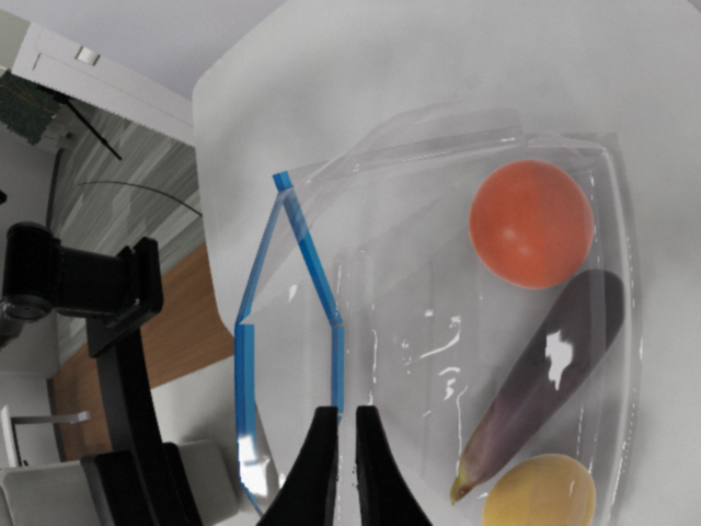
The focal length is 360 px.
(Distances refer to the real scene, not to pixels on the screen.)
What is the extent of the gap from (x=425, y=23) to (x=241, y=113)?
24.9 centimetres

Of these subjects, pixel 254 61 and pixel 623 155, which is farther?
pixel 254 61

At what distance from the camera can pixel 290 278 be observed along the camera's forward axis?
13.12 inches

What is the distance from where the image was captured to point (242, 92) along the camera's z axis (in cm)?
42.5

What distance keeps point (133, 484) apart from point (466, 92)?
61.9 cm

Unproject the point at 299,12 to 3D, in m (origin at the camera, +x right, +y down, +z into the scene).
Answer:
(-0.069, -0.339, 0.401)

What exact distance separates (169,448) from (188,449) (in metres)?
0.120

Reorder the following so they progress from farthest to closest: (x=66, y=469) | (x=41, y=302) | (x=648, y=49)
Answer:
(x=66, y=469) → (x=41, y=302) → (x=648, y=49)

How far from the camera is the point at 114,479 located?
353mm

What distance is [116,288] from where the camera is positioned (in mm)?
353

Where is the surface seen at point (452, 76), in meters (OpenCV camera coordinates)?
(0.091, -0.165, 0.279)

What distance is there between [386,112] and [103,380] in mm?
562

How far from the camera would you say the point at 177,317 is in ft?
5.303

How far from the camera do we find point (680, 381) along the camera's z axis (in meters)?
0.160

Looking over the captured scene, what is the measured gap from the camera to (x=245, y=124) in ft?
1.336

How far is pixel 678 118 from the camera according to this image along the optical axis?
0.579ft

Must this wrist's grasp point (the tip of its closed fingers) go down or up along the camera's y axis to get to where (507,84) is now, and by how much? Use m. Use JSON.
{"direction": "up", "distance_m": 0.198}

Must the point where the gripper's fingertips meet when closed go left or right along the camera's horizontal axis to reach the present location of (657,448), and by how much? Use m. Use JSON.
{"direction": "right", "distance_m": 0.213}

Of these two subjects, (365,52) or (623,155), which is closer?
(623,155)

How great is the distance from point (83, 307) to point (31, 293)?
0.075m

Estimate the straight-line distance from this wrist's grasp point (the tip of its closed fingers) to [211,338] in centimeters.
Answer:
151.4

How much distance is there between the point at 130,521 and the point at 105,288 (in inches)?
12.86

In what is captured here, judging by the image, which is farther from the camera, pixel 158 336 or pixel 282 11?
pixel 158 336

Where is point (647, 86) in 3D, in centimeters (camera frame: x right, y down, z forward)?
(23.6, -14.0, 19.0)

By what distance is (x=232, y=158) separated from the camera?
16.07 inches

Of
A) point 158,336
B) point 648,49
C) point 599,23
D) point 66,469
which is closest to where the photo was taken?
point 648,49

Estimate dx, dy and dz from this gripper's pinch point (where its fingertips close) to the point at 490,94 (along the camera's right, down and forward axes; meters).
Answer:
(0.117, -0.190, 0.156)
